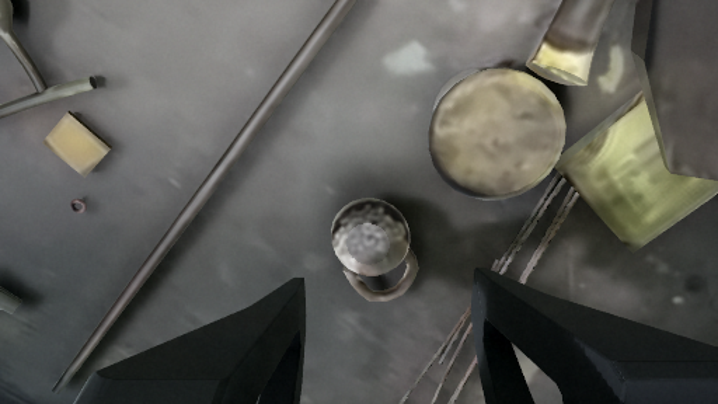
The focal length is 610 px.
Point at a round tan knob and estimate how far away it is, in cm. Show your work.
Location: (515, 126)
Opposite edges: (427, 129), (565, 139)
Size in pixels = √((565 - 427)² + (139 - 129)²) = 138 px
Real size ≈ 3.3 cm
Depth = focal length · real size / size in pixels = 610 · 3.3 / 138 = 14.6 cm
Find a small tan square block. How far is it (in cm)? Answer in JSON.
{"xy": [90, 150], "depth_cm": 16.6}
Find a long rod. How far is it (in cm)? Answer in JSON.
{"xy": [225, 163], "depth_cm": 16.5}
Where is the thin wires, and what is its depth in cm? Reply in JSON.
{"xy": [547, 234], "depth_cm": 17.8}
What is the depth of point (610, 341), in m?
0.085
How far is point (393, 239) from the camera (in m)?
0.166
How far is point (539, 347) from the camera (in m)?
0.102
